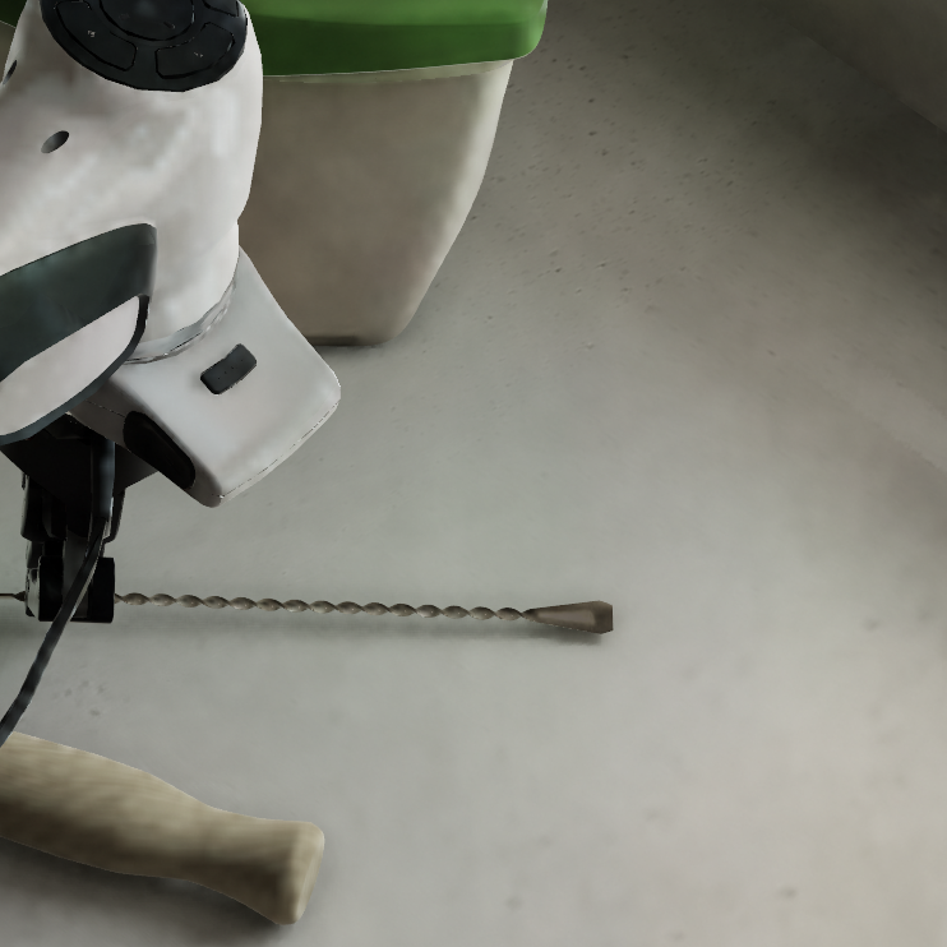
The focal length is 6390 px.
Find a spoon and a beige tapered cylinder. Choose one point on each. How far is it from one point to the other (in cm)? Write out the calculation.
Spoon: at (587, 613), depth ≈ 237.3 cm
Beige tapered cylinder: at (49, 799), depth ≈ 227.5 cm
Gap across the image ≈ 20.9 cm
Depth gap = 237.3 - 227.5 = 9.8 cm
Total distance = √(gap across the image² + depth gap²) = √(20.9² + 9.8²) = 23.1 cm
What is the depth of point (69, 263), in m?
2.054
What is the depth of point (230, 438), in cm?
215.6
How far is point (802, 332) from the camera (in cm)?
247.5
